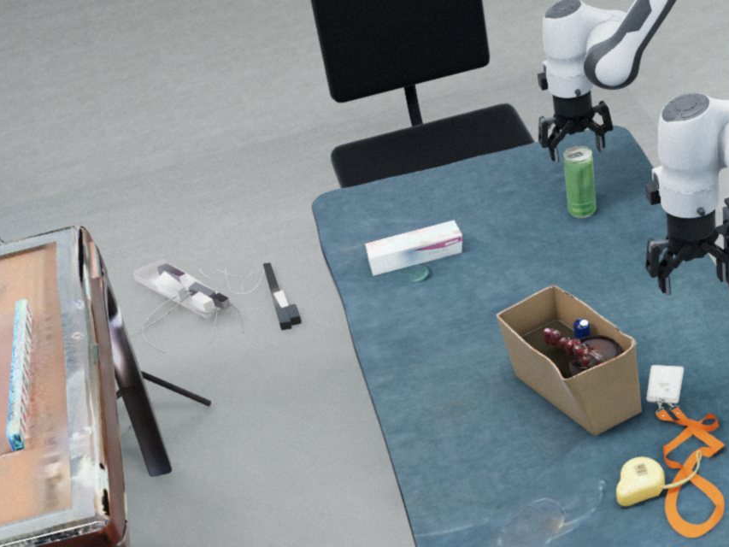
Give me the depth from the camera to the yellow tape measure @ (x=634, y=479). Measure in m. Approximately 2.55 m.
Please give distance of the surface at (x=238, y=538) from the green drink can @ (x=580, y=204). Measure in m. Approximately 1.18 m.
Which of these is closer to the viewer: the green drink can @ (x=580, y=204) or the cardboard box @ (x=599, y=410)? The cardboard box.
